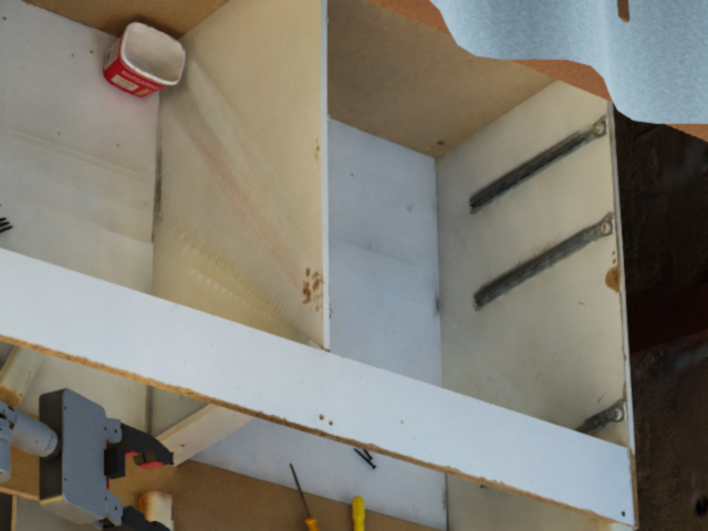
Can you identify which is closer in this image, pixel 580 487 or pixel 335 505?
pixel 580 487

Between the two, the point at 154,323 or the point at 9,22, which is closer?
the point at 154,323

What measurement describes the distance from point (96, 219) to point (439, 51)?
716mm

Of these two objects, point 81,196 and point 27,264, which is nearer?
point 27,264

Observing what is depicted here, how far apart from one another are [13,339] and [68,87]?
0.994 metres

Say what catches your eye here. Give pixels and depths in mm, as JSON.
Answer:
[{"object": "white panel", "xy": [202, 364], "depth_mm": 3905}, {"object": "yellow screwdriver", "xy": [356, 513], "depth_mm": 4584}, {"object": "red margarine tub", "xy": [159, 58], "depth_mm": 4730}]

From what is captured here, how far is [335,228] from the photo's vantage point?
16.036 ft

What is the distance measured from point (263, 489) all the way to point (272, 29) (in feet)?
2.564

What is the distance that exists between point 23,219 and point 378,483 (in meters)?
0.802

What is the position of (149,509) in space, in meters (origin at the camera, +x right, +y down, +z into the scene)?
(-0.331, 0.395, 4.285)

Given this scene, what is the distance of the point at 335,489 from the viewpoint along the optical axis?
15.192 ft

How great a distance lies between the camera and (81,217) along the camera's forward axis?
14.819 feet

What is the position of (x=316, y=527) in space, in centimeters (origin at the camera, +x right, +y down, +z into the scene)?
(-6.3, 44.4, 448.7)

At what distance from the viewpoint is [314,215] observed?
4.192 meters

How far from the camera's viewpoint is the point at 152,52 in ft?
15.498

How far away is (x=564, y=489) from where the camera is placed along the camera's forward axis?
4276 millimetres

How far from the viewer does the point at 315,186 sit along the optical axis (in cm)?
421.3

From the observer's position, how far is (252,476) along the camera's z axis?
14.844 feet
